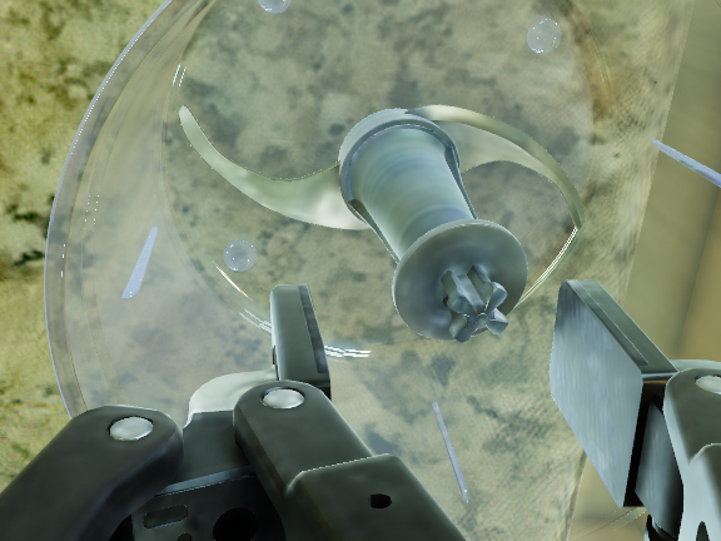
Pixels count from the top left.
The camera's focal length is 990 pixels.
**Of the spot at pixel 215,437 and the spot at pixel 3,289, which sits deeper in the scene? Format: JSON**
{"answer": "spot at pixel 3,289"}

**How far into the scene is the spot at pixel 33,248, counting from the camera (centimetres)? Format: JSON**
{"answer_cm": 25.9}

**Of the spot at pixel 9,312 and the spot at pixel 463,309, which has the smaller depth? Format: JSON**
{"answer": "spot at pixel 463,309"}

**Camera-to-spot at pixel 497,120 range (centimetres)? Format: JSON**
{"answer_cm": 23.8}

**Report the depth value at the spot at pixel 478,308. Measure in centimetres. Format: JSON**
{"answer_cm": 18.6}

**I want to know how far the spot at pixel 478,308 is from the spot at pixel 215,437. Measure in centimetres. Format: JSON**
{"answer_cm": 7.5}

